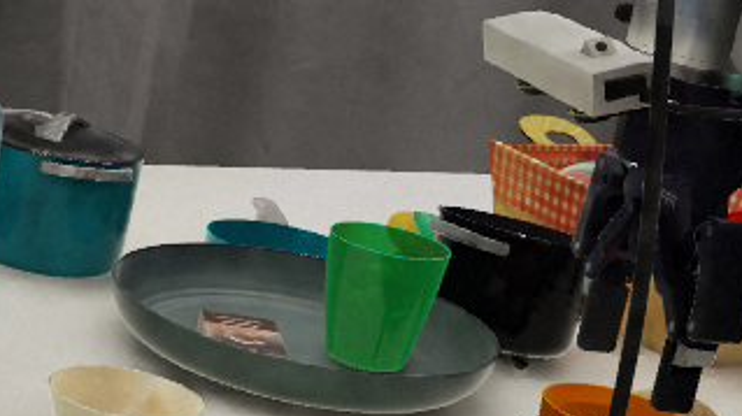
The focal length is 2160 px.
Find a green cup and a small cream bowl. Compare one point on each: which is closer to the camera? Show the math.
Green cup: pixel (403, 280), depth: about 132.3 cm
Small cream bowl: pixel (110, 403), depth: about 115.6 cm
Compare the depths: 115.6 < 132.3
Closer: small cream bowl
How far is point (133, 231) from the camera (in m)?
1.58
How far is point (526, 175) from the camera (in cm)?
164.7
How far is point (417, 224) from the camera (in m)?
1.60
